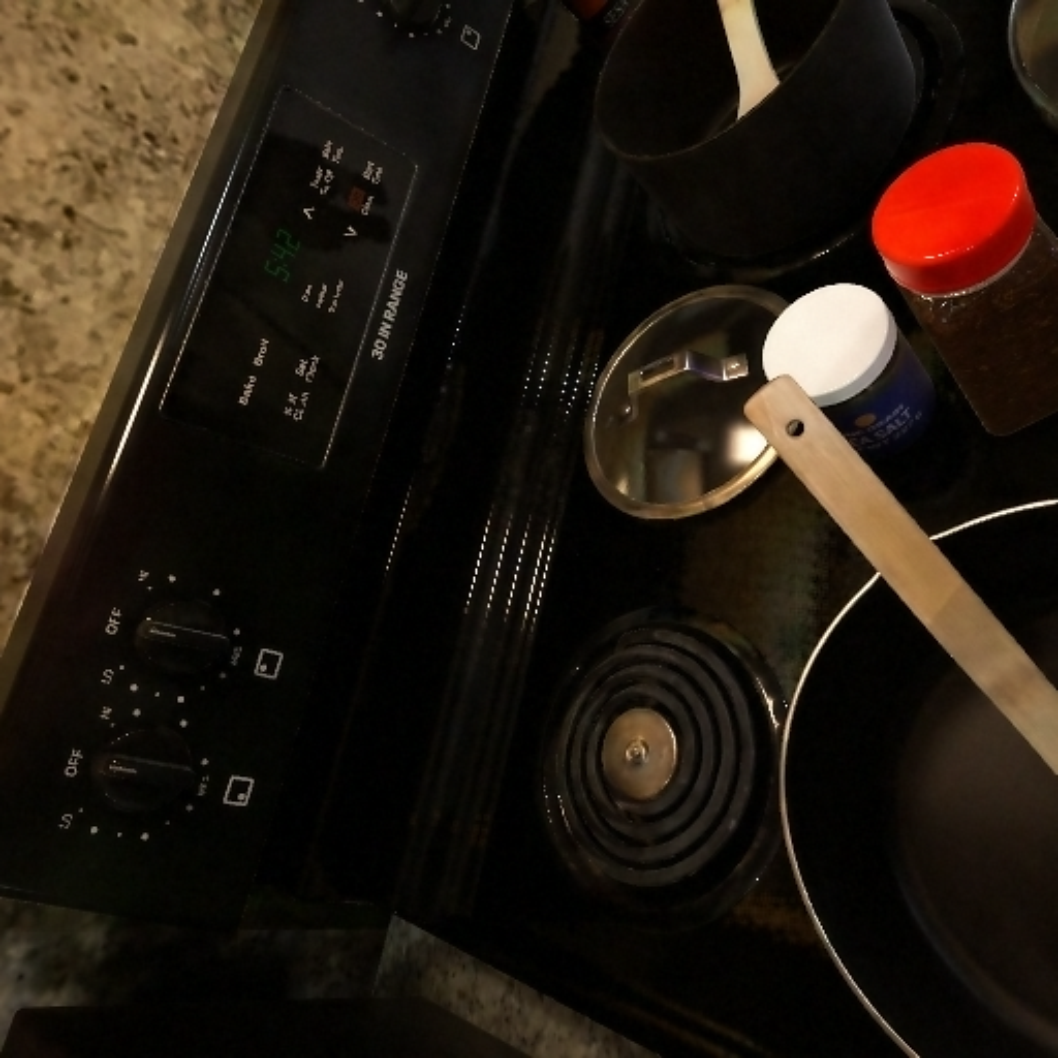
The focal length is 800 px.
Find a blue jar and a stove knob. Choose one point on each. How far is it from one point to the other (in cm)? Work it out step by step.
Blue jar: pixel (868, 414), depth ~ 41.2 cm
Stove knob: pixel (160, 641), depth ~ 43.2 cm
Offset in the image plane ~ 39.4 cm
Depth offset = 43.2 - 41.2 = 2.0 cm
Total distance = sqrt(offset in the image plane**2 + depth offset**2) = sqrt(39.4**2 + 2.0**2) = 39.5 cm
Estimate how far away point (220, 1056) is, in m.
0.410
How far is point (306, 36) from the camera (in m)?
0.528
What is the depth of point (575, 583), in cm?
57.4
